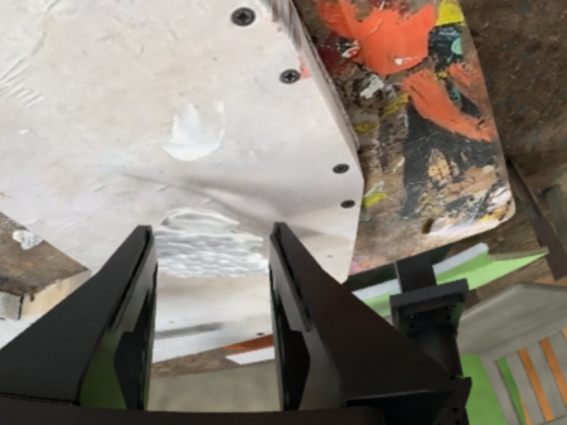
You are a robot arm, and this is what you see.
What's the range from the camera to the grey chair @ (512, 327)? I need it in centimeters. Answer: roughly 139.2 centimeters
What's the range from the camera to the green panel @ (461, 265)? I need it in centimeters. Answer: roughly 65.0 centimeters
What's the range from the camera to pixel (92, 280)? I need it in centimeters. Answer: roughly 11.0 centimeters
What's the range from the camera to pixel (20, 212)? I need it in centimeters. Answer: roughly 25.5 centimeters
What's the range from the camera to pixel (47, 40)? I need it in centimeters. Answer: roughly 15.9 centimeters
What's the range from the camera to pixel (69, 396)? I need it in centimeters. Answer: roughly 7.5 centimeters
Quick one: depth of pixel (129, 111)? I need it in centimeters. Answer: roughly 19.7 centimeters
Say the depth of pixel (253, 304). I need it in centimeters. Answer: roughly 40.0 centimeters
